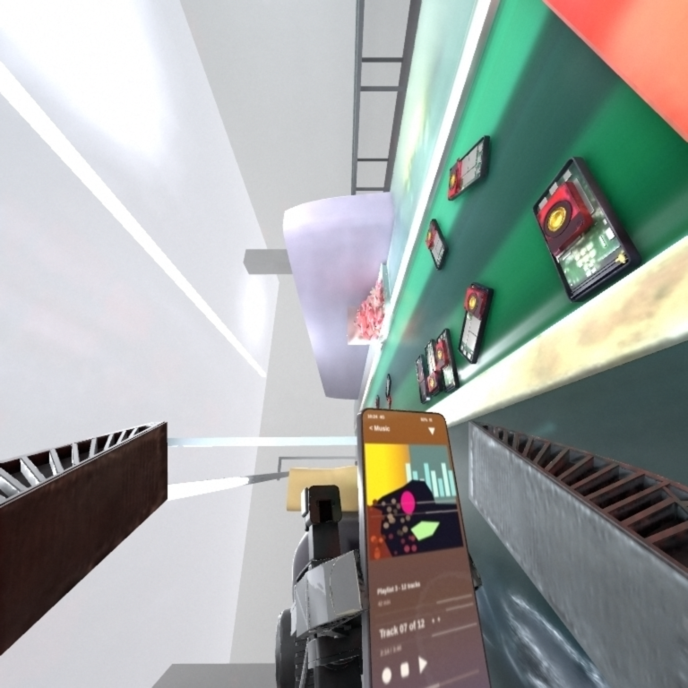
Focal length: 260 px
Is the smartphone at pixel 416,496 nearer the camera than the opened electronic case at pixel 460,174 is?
yep
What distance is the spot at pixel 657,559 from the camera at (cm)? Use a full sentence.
The distance from the camera to the spot at pixel 657,559 is 3.4 cm.
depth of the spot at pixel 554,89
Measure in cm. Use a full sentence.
The spot at pixel 554,89 sits 23.7 cm from the camera.
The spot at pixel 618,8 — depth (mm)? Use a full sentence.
The spot at pixel 618,8 is at a depth of 159 mm.
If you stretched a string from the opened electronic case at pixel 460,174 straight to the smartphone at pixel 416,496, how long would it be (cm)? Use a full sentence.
In the real scene, the opened electronic case at pixel 460,174 and the smartphone at pixel 416,496 are separated by 46.3 cm, point to point.
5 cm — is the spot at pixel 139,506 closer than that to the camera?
nope
